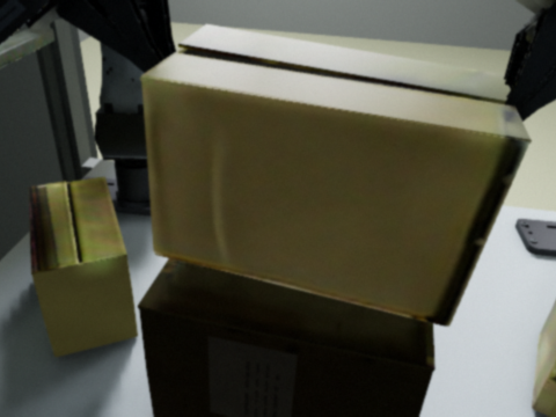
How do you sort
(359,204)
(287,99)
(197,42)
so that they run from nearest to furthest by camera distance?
(287,99), (359,204), (197,42)

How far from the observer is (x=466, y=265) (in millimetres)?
300

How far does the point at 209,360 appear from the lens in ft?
1.21

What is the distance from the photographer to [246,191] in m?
0.31

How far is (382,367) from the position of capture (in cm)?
33.4

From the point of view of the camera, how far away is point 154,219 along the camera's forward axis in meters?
0.34

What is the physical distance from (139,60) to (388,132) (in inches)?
6.33

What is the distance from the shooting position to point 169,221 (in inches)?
13.18

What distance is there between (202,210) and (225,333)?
90 millimetres

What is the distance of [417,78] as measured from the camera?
12.25 inches

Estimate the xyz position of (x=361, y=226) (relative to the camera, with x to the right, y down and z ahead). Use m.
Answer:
(0.049, 0.011, 0.302)

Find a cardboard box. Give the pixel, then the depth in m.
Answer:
(222, 137), 0.291 m

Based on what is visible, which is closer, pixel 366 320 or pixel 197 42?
pixel 197 42

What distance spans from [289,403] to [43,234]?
0.27 metres

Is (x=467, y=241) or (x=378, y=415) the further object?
(x=378, y=415)

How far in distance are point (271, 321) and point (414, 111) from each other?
17.0 centimetres

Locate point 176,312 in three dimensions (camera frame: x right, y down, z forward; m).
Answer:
(-0.071, 0.072, 0.354)

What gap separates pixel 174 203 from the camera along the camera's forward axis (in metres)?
0.33
